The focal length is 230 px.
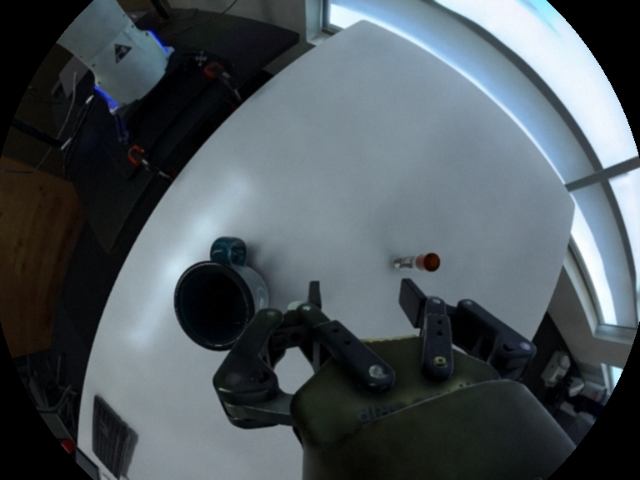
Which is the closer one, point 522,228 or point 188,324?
point 188,324

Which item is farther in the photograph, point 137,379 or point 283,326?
point 137,379

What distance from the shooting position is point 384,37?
1.206ft

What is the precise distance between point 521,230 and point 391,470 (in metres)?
0.493

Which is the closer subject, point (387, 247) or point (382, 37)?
point (387, 247)

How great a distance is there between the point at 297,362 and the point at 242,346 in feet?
0.854

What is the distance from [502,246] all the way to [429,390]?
1.300ft

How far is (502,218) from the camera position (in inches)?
12.88

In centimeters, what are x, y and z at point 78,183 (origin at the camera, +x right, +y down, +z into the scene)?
(-59.2, -13.8, 31.8)

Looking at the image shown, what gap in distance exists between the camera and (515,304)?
12.28 inches

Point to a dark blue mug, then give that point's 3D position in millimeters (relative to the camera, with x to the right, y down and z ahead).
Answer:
[219, 285], at (-144, 65, 301)

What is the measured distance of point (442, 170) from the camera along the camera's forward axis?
0.334 meters

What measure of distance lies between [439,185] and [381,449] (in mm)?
377

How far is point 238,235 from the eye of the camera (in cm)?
32.2

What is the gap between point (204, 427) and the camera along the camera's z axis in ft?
0.942

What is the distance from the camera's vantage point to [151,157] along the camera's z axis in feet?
1.045

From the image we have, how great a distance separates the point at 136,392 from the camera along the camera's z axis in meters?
0.289

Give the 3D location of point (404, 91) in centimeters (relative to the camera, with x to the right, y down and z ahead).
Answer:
(16.2, -28.4, 34.9)
